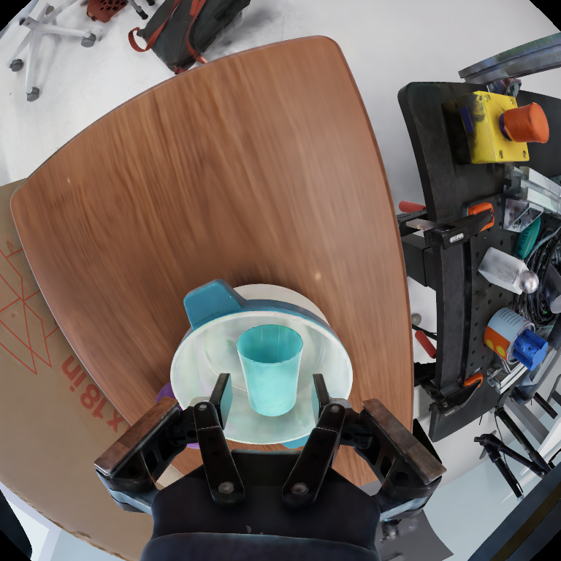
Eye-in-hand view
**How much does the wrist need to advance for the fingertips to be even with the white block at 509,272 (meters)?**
0.045 m

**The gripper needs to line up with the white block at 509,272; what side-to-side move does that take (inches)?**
10.0 in right

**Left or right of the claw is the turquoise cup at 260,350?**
Left

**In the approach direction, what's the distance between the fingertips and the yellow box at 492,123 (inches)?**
0.7 in

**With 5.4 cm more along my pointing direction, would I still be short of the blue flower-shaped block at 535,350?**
No

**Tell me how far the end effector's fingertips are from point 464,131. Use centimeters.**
29.4 cm

